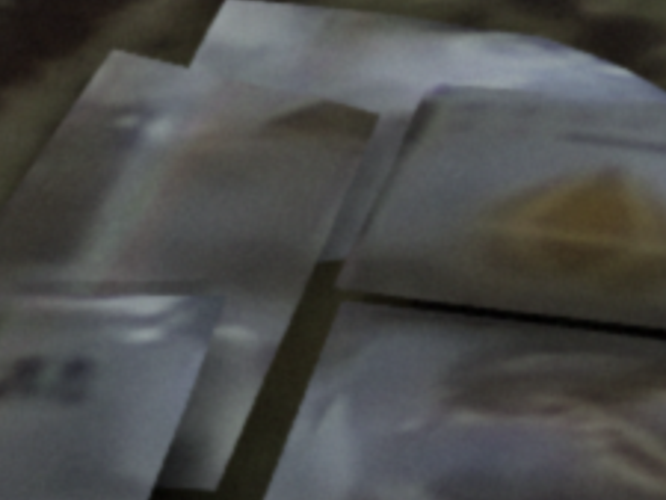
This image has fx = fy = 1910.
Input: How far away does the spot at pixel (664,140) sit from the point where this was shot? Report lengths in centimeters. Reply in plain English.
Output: The distance from the camera to the spot at pixel (664,140) is 17.8 cm.
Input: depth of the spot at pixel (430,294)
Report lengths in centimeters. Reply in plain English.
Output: From the viewpoint of this photo, the spot at pixel (430,294) is 16.2 cm away.
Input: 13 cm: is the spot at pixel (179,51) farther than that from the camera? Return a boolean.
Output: true
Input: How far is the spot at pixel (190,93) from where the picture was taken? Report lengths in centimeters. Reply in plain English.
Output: The distance from the camera to the spot at pixel (190,93) is 18.8 cm.
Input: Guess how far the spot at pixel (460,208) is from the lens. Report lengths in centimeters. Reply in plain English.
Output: The depth of the spot at pixel (460,208) is 17.1 cm.
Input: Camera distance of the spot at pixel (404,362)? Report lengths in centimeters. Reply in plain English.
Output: The spot at pixel (404,362) sits 15.5 cm from the camera.
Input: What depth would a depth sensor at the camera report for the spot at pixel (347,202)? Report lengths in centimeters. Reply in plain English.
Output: The range from the camera to the spot at pixel (347,202) is 17.8 cm.
